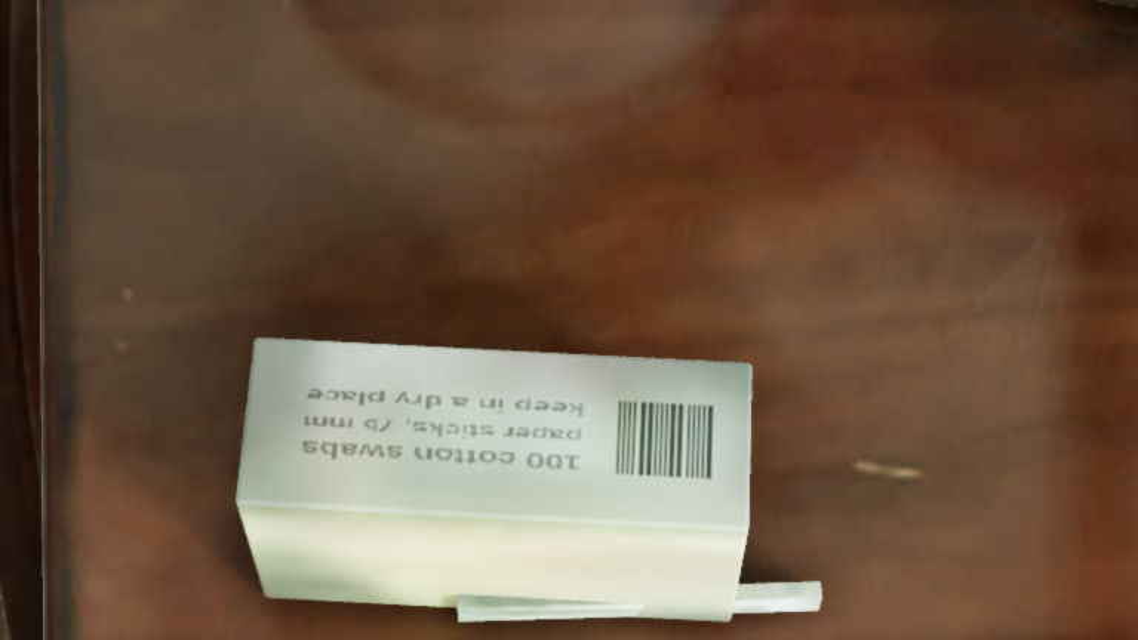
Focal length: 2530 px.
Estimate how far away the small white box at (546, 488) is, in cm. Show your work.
True size: about 10.2 cm
Edge pixels: (238, 473), (749, 499)
Size in pixels = sqrt((749 - 238)^2 + (499 - 473)^2) = 512 px
Distance from the camera = focal length * true size / size in pixels = 2530 * 10.2 / 512 = 50.4 cm
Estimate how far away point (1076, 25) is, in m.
0.619
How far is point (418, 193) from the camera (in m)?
0.598
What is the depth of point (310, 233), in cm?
59.3
